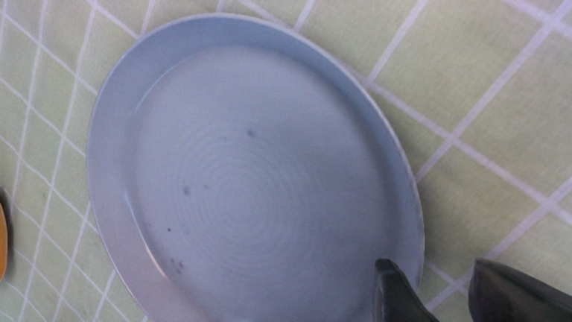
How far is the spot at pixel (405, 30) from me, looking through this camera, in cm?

About 12.7 cm from the camera.

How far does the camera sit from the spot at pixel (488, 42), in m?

The camera is 0.117 m from the spot at pixel (488, 42).

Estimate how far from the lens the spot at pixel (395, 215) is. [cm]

I'd estimate 14.3 cm.

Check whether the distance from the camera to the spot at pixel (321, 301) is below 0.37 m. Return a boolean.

true

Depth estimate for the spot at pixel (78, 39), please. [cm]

20.3 cm from the camera.

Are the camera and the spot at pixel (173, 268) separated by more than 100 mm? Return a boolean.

true

